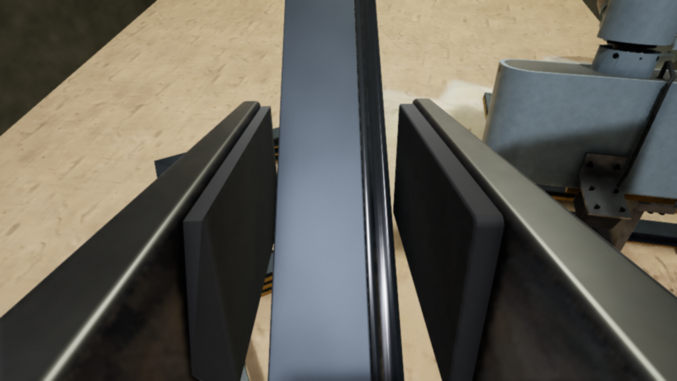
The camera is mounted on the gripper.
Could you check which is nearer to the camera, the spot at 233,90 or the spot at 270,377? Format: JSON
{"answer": "spot at 270,377"}
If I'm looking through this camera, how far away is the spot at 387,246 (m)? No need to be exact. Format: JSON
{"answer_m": 0.09}
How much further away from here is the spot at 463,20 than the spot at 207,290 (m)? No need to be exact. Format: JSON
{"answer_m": 0.78}
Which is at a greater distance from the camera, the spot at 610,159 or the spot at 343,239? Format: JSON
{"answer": "spot at 610,159"}
